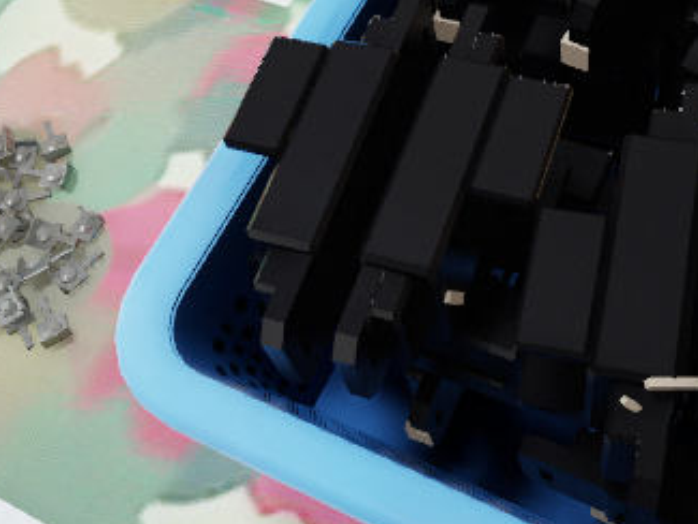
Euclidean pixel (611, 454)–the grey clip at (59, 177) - 19.4 cm.
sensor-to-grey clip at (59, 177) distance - 30.1 cm.
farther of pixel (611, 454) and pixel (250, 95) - Pixel (250, 95).
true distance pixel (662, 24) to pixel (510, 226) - 6.1 cm.
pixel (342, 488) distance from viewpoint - 17.7 cm.
